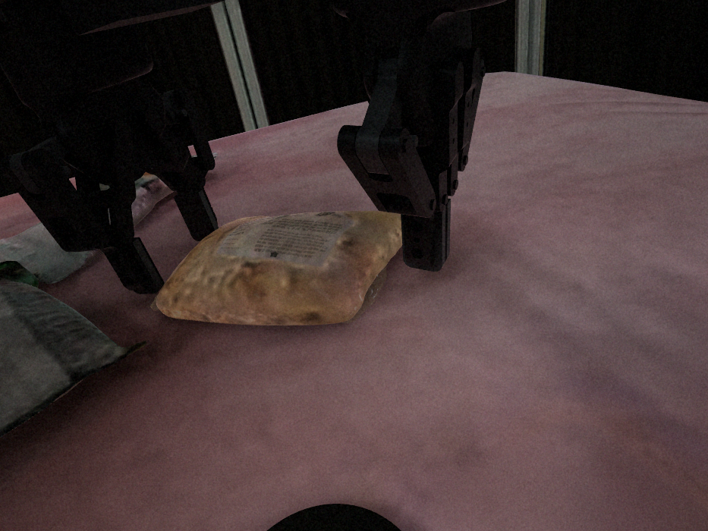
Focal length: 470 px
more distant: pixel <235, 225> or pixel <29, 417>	pixel <235, 225>
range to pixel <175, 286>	27.6cm
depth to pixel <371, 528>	14.4cm
